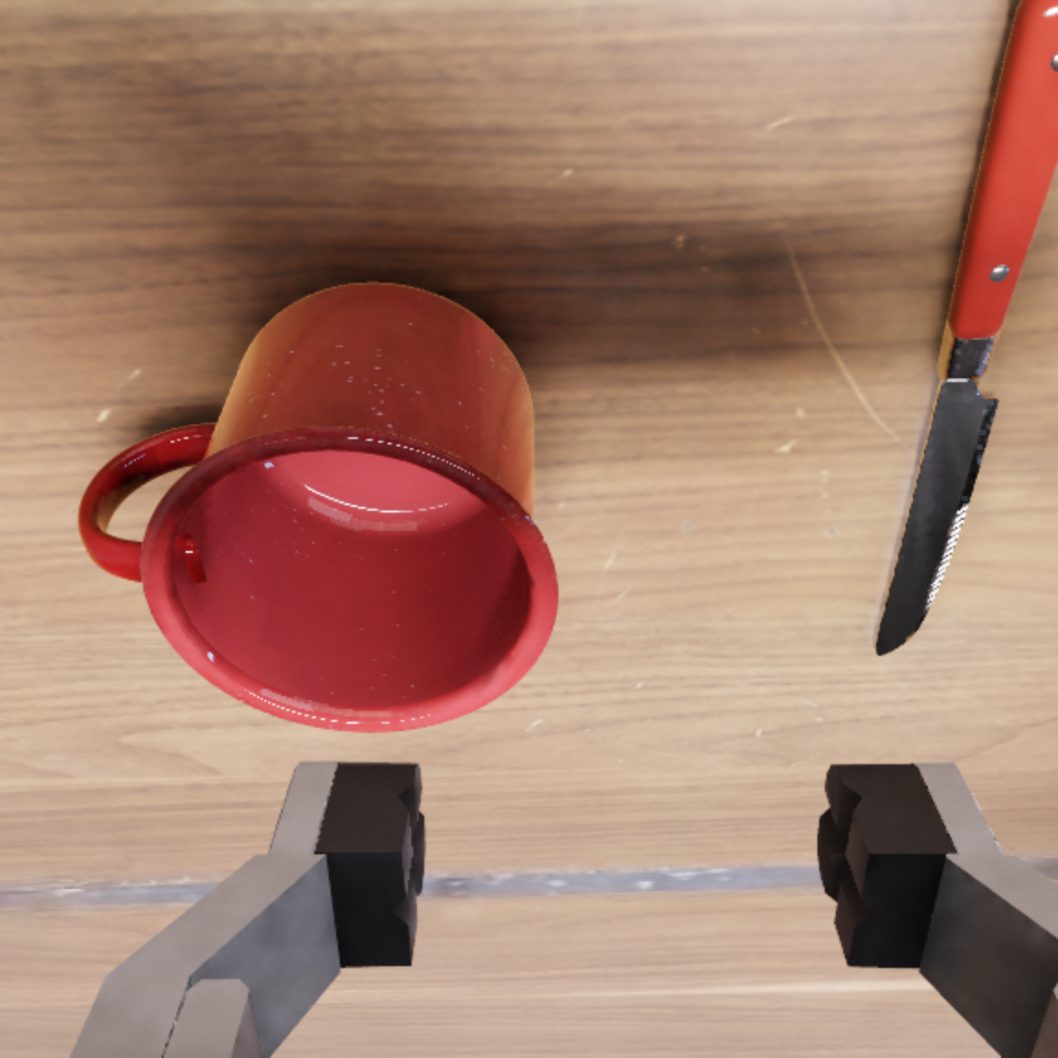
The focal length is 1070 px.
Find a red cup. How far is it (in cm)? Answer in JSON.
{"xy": [359, 463], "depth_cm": 31.1}
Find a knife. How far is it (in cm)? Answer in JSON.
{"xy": [992, 269], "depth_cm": 26.5}
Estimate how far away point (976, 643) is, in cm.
36.7
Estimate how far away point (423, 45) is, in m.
0.24
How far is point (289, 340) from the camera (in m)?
0.26
